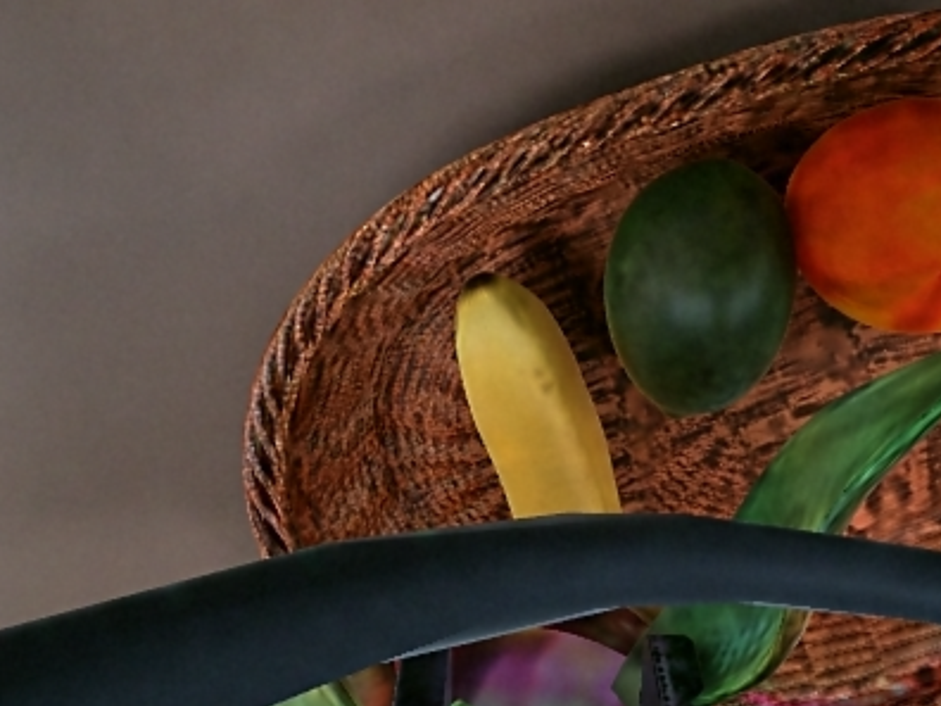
how wide is the green avocado seen at <697, 312>, more than 30 mm? yes
Which is farther away in this picture, the orange fruit seen at <868, 231> or the yellow banana seen at <559, 431>? Tell me briefly. The yellow banana is further away.
Tell me the distance from the viewpoint to the green avocado seen at <697, 312>. Tell me briefly. Close to 254 mm.
